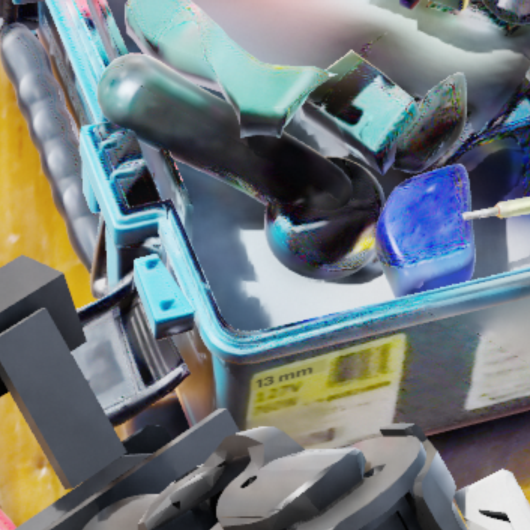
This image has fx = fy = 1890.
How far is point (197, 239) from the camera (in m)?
0.709
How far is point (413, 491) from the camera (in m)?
0.427
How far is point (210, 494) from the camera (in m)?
0.490
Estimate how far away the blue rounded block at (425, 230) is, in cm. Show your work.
Actual size ≈ 3.6 cm
Endpoints: (374, 243), (471, 220)
Size in the image = √((471 - 374)² + (243 - 220)²) = 100 px
Depth = focal length · actual size / size in the image = 1890 · 3.6 / 100 = 68.0 cm
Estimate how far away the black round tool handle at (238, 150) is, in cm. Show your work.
Actual size ≈ 10.1 cm
Endpoints: (102, 74), (339, 208)
Size in the image = √((339 - 102)² + (208 - 74)²) = 272 px
Depth = focal length · actual size / size in the image = 1890 · 10.1 / 272 = 70.2 cm
